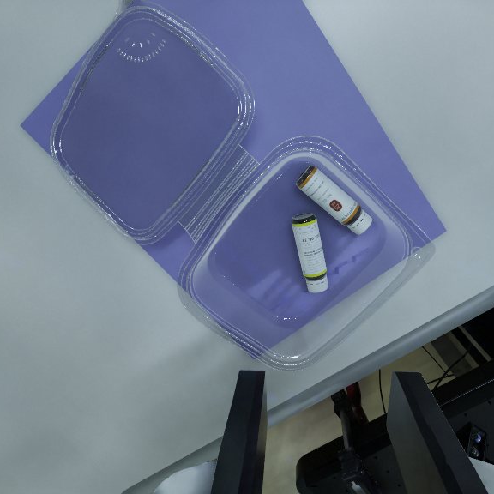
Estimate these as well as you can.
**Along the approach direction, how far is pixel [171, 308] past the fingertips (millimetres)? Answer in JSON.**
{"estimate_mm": 240}

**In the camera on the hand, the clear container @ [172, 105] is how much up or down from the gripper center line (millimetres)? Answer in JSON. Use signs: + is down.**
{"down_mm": -100}

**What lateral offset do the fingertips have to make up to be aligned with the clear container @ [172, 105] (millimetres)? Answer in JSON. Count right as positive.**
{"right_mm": -107}

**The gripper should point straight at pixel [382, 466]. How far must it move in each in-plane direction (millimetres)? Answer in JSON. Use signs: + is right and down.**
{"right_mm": 102, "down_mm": 310}

